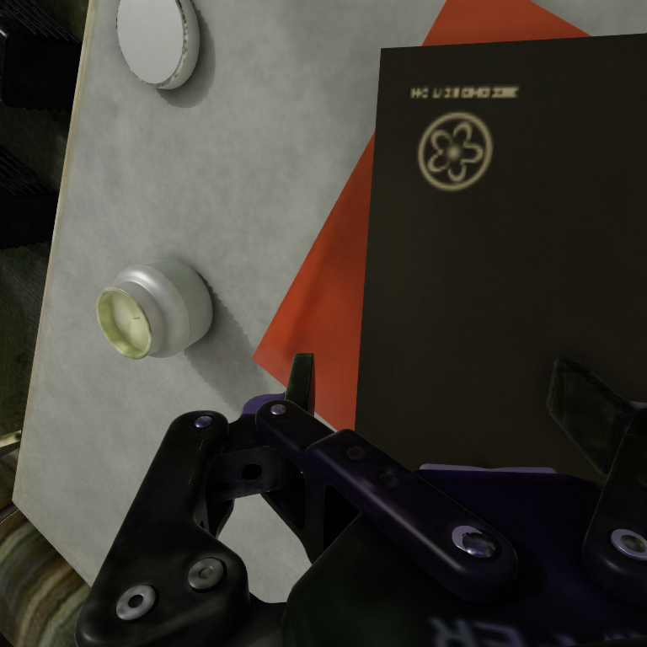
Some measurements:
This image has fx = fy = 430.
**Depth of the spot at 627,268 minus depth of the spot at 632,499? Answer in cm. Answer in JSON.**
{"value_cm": 6.9}

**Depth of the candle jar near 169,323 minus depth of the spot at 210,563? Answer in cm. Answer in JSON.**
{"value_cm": 25.9}

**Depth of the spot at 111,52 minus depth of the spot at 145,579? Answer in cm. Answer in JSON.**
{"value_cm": 25.4}

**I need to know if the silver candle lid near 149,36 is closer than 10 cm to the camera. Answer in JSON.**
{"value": false}

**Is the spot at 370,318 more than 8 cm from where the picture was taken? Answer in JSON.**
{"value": true}

